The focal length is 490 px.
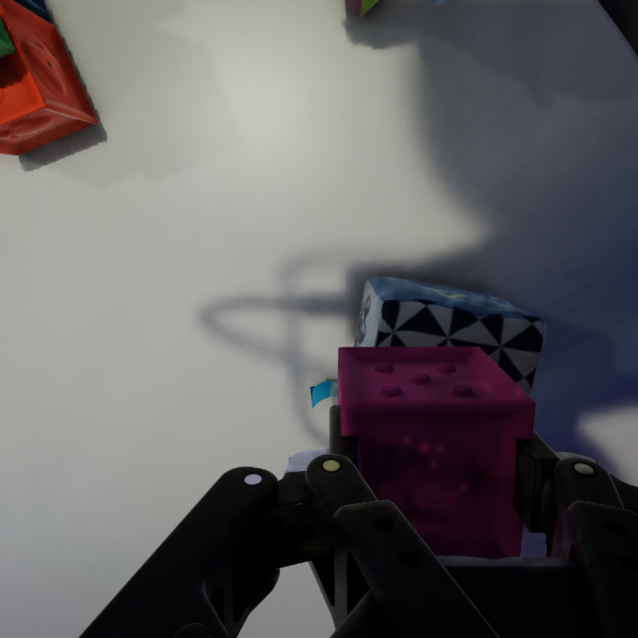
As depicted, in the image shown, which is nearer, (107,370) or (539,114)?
(539,114)

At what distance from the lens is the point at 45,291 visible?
1.020 feet

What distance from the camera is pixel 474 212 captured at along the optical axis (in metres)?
0.292

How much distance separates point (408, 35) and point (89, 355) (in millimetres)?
271

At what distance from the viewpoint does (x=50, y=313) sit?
314 millimetres

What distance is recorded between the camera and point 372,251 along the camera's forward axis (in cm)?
29.9

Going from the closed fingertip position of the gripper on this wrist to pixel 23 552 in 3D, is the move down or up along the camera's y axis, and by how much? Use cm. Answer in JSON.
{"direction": "down", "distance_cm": 13.3}

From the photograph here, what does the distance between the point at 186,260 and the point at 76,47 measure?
130 mm

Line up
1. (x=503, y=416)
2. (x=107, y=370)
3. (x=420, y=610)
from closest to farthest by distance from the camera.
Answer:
(x=420, y=610), (x=503, y=416), (x=107, y=370)

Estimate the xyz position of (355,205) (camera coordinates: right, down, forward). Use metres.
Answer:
(0.021, -0.067, 0.293)

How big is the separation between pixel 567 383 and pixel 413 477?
0.217m

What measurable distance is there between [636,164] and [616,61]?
0.057 m

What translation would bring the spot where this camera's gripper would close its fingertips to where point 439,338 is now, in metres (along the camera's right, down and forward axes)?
(0.023, -0.028, 0.061)

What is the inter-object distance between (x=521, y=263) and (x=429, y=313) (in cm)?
10.6

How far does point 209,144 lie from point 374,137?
0.095 metres

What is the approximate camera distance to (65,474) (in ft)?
1.124

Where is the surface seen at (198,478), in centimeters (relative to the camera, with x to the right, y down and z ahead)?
(-8.3, 11.0, 34.1)

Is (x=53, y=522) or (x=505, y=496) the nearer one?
(x=505, y=496)

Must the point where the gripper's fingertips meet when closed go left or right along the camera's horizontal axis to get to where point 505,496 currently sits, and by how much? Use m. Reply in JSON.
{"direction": "right", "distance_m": 0.021}

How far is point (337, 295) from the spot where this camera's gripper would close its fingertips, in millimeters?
150

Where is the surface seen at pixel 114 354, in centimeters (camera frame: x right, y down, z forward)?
(-13.3, 2.3, 32.0)

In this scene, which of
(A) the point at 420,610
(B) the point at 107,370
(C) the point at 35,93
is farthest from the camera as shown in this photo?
(B) the point at 107,370

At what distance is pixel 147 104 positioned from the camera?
282mm

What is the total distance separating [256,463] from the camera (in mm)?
336

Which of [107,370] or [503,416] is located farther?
[107,370]

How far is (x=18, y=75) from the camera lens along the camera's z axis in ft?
0.765

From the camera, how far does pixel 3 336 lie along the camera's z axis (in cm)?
31.9
